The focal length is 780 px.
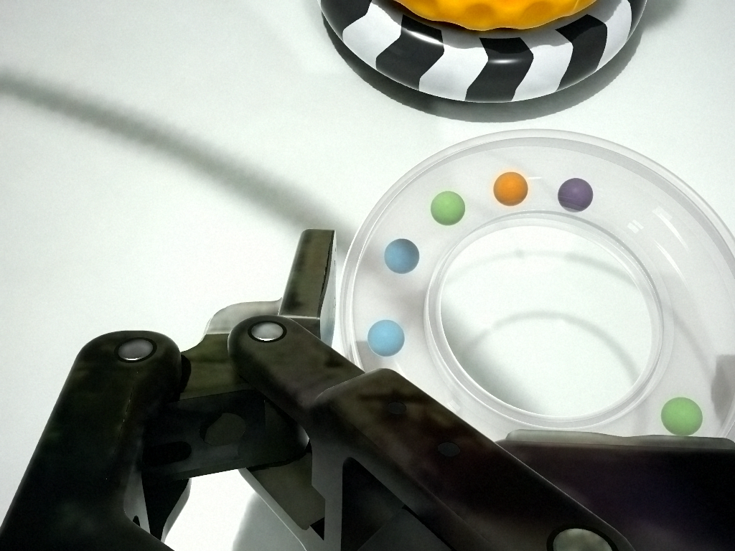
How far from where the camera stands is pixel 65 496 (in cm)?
8.6

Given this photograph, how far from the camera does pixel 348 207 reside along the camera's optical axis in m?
0.223

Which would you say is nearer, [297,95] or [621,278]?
[621,278]

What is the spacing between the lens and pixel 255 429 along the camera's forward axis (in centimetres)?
11.8

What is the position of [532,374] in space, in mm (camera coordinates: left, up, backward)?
(-42, -25, -200)

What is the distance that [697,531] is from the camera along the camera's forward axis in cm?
8.8

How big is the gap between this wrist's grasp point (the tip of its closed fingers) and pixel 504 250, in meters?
0.043

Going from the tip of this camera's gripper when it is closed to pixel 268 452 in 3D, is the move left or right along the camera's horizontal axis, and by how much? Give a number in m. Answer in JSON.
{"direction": "left", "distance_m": 0.052}

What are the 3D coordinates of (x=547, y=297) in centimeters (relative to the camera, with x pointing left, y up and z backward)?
(-4.8, -0.6, -21.0)

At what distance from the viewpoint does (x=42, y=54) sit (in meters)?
0.250

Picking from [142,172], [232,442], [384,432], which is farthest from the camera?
[142,172]

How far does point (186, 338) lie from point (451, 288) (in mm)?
71

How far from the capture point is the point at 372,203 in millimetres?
224

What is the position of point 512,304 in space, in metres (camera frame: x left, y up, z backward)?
(-0.039, -0.008, -0.209)

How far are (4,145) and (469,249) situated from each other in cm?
14.1

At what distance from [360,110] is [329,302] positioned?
115 mm

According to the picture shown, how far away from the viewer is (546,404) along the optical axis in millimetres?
196

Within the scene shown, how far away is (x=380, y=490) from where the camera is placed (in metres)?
0.105

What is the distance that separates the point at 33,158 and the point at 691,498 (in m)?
0.205

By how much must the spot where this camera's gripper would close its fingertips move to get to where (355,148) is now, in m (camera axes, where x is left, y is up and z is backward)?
(0.040, 0.033, -0.059)

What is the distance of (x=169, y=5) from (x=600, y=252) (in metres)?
0.160

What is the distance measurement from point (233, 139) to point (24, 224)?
6.4 centimetres

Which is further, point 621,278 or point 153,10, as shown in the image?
point 153,10

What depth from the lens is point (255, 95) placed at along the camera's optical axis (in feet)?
0.793

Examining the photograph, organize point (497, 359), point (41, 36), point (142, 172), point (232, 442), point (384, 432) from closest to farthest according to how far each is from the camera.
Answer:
1. point (384, 432)
2. point (232, 442)
3. point (497, 359)
4. point (142, 172)
5. point (41, 36)

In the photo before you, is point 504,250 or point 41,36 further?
point 41,36

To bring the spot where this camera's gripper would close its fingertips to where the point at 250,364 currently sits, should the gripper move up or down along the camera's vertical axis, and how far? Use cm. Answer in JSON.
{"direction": "down", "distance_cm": 1.7}
